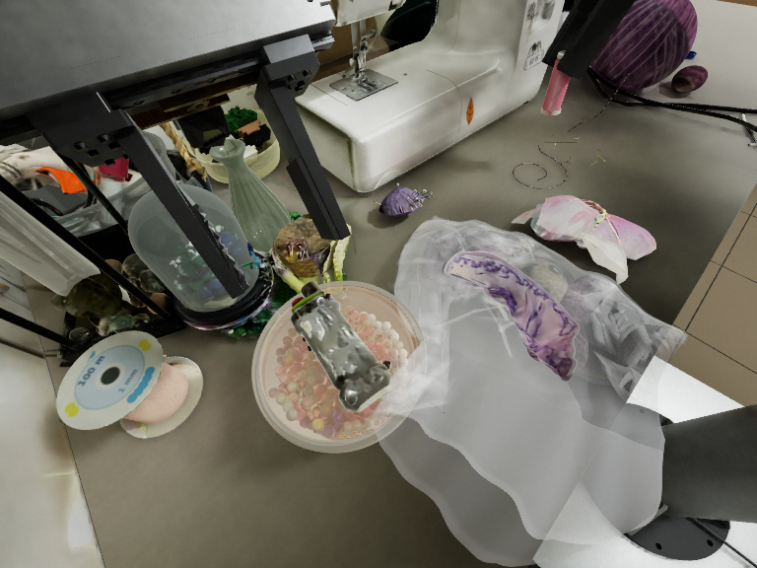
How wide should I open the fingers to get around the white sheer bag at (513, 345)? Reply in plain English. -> 150 mm
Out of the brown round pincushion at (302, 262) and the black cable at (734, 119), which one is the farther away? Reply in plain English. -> The black cable, I'd say.
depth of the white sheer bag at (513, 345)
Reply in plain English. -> Close to 194 mm.
